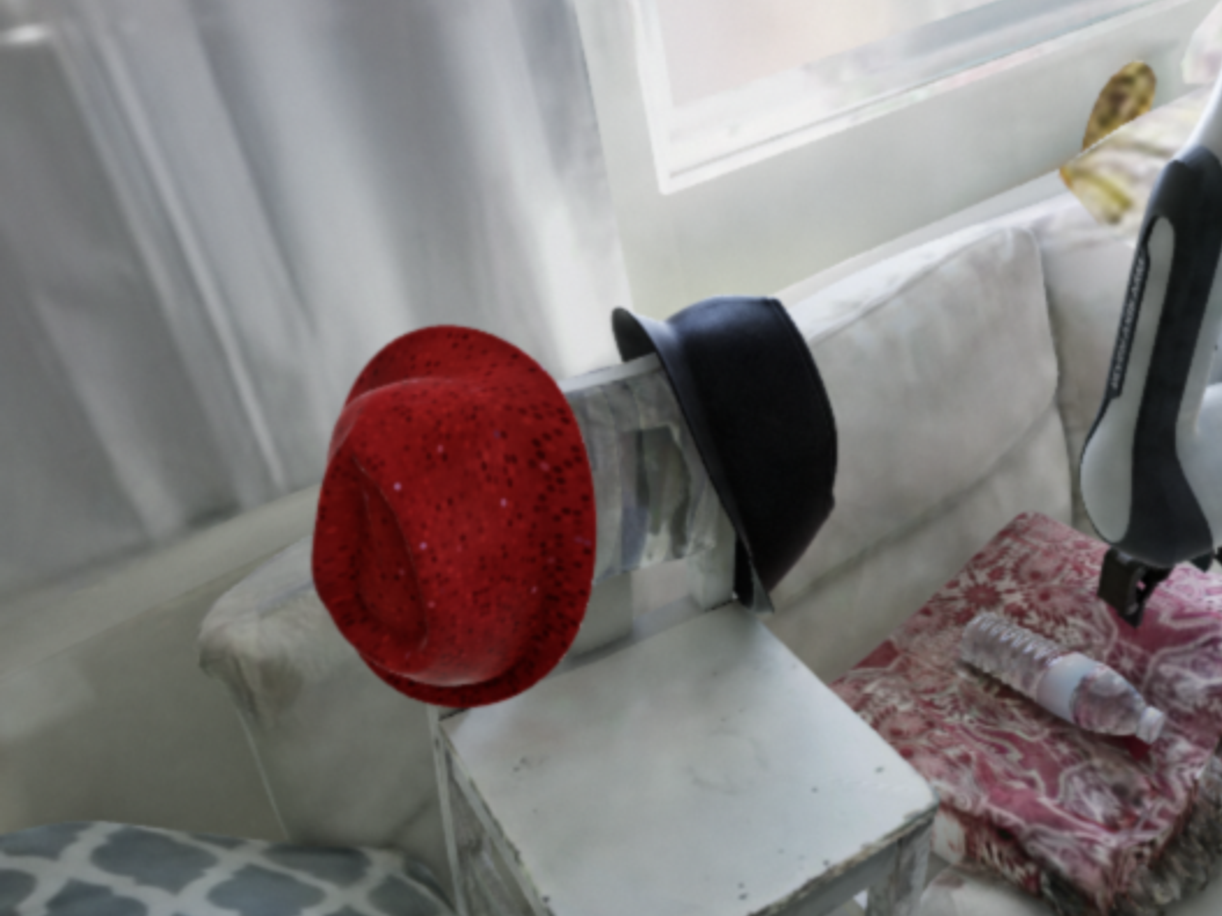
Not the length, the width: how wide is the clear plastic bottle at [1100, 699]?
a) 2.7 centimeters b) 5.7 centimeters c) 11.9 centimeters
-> b
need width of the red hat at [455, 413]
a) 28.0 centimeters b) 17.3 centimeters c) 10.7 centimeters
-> b
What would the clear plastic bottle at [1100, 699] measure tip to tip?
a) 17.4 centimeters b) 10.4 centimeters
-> a
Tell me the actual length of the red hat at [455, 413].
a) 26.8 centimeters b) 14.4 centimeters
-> a
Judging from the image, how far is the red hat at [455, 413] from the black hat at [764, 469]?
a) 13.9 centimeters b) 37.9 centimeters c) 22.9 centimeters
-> c
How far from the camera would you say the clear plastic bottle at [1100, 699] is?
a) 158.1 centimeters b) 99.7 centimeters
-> b
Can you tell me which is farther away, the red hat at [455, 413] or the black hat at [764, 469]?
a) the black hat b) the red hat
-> a
